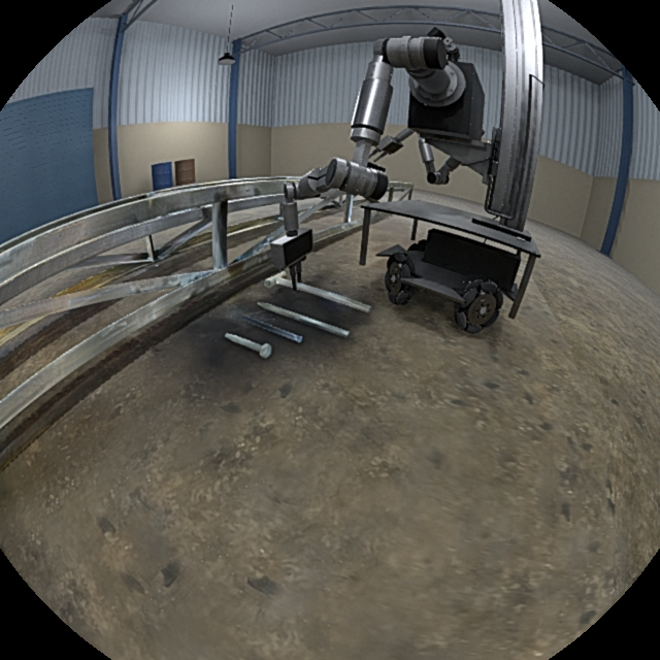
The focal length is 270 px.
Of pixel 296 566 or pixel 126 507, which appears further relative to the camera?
pixel 126 507

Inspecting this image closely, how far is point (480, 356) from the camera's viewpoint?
0.701 meters

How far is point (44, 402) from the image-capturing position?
42.2cm

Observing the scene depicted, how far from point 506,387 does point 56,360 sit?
1.086m

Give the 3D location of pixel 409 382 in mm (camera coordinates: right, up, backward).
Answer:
(187, -122, -612)

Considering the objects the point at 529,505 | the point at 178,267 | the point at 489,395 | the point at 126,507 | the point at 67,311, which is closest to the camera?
the point at 126,507

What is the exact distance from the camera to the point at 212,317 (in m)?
0.803

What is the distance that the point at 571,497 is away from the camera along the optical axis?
319mm

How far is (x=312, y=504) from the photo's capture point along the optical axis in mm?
368

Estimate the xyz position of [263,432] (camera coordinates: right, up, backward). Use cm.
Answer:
(-12.6, -19.4, -48.0)

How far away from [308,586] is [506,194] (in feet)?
3.261

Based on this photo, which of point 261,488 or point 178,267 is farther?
point 178,267

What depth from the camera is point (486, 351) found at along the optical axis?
72.2cm

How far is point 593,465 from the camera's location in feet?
1.191

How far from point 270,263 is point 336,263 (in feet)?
0.992

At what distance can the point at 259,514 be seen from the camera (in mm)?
346

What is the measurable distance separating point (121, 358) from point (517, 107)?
1333 millimetres

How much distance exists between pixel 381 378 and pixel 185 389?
0.453 metres

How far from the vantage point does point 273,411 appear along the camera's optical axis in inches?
20.60

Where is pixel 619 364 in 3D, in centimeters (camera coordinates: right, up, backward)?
(120.7, -14.4, -66.7)

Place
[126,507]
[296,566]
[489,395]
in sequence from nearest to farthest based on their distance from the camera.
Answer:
[296,566]
[126,507]
[489,395]

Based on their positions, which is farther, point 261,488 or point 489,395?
point 489,395

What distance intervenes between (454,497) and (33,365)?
1.226 metres
